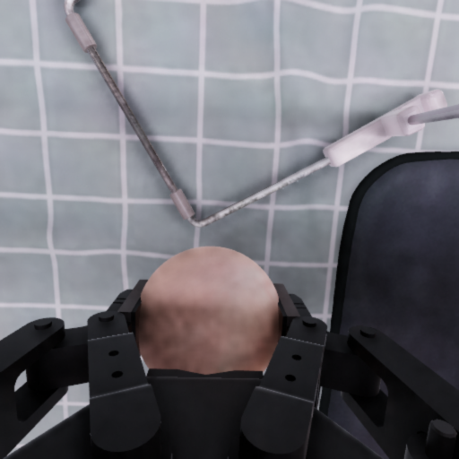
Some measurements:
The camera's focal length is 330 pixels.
(1) How far past the fingertips, in the pointing direction, is the wire rack at (413, 114) in centimetres? Use a full sentence.
Solution: Along where the gripper points, the separation between its tips and the wire rack at (413, 114) is 1.6 centimeters.
(2) If the end effector should aim straight at the wire rack at (413, 114), what in-plane move is needed in centimetres? Use a full sentence.
Solution: The end effector points straight at the wire rack at (413, 114) after shifting 9.7 centimeters right and 8.8 centimeters up.
